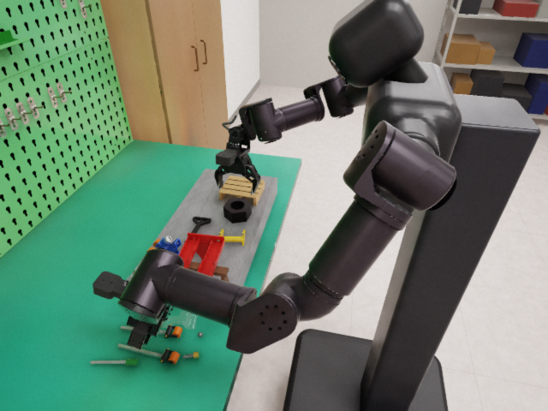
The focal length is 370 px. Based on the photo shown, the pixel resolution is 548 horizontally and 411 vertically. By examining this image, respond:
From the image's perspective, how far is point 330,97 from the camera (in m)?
1.187

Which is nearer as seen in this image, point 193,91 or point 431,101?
point 431,101

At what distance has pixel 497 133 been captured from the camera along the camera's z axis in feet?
2.172

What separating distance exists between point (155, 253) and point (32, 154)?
0.919m

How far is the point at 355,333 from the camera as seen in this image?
6.494 ft

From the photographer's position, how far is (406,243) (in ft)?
3.158

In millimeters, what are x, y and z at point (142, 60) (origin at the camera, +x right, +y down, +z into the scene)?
(-642, -709, 1829)

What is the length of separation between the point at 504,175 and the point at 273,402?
1.433 m

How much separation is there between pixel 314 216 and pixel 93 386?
6.685 feet

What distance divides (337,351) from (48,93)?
1518 millimetres

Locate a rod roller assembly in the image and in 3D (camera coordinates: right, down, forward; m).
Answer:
[163, 356], at (-0.280, 0.385, 0.954)

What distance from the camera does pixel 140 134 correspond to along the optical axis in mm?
2075

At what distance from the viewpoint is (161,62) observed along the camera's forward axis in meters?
1.852

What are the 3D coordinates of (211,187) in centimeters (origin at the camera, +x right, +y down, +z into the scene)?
(-24.2, -6.8, 145.8)

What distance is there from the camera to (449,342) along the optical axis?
194.2cm

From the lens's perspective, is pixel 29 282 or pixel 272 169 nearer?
pixel 29 282

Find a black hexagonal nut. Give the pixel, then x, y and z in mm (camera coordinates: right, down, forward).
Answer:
(237, 215), at (-123, 33, 1269)

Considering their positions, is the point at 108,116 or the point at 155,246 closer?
the point at 155,246

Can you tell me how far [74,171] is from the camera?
1541 mm
